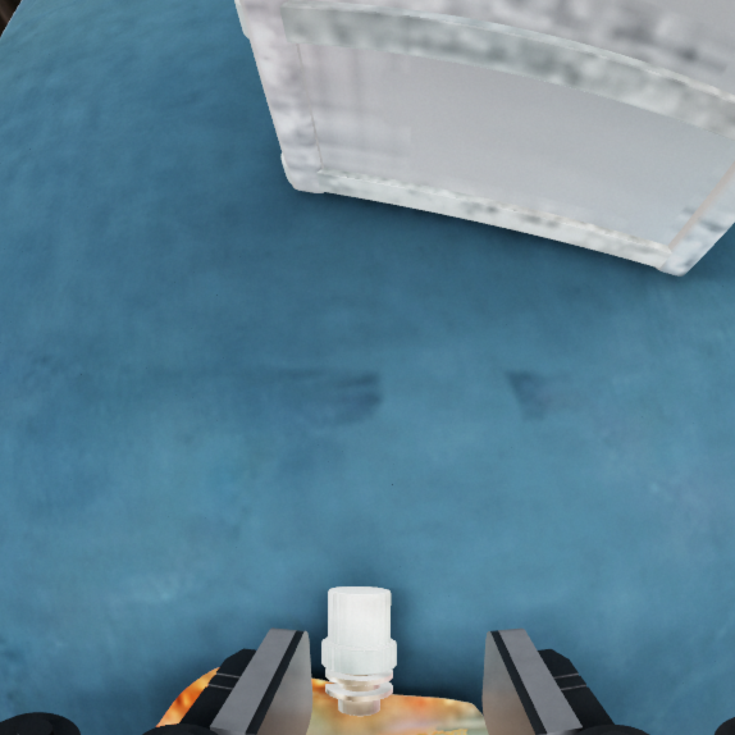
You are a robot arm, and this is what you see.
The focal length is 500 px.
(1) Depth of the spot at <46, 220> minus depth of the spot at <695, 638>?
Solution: around 55 mm
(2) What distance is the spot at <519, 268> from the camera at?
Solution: around 146 mm
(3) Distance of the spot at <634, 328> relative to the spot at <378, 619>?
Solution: around 110 mm
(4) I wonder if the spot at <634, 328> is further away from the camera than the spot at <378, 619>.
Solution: yes
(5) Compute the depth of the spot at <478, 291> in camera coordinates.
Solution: around 145 mm
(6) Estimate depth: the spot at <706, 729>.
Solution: around 99 mm
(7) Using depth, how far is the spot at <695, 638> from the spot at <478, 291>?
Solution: around 124 mm
